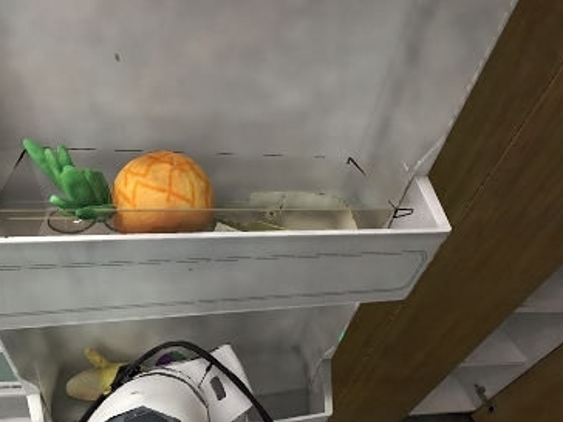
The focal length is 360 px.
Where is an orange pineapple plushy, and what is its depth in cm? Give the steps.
Location: (146, 178)
Opposite edges: (51, 178), (213, 192)
Span in the image = sqrt((213 - 51)**2 + (192 - 178)**2) = 163 px
Actual span ~ 13.0 cm
Distance from the camera = focal length * actual span / span in the image = 360 * 13.0 / 163 = 28.7 cm
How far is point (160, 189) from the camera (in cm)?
27.6
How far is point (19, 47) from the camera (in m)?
0.294
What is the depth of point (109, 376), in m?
0.537
